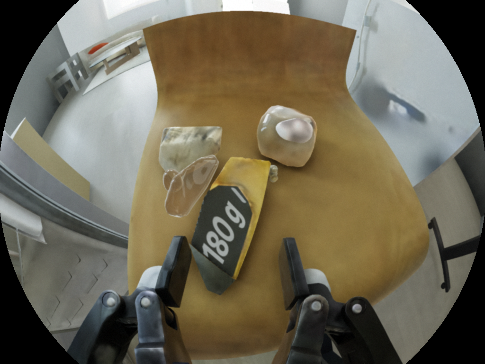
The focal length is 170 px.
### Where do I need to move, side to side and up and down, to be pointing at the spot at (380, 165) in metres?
Right: 0.186 metres / up: 0.017 metres

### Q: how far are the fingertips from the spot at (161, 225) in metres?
About 0.073 metres

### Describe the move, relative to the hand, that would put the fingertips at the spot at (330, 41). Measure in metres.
Right: 0.159 metres / up: 0.200 metres / forward: 0.220 metres

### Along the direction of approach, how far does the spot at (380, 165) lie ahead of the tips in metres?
About 0.090 metres

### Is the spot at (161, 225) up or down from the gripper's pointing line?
Down

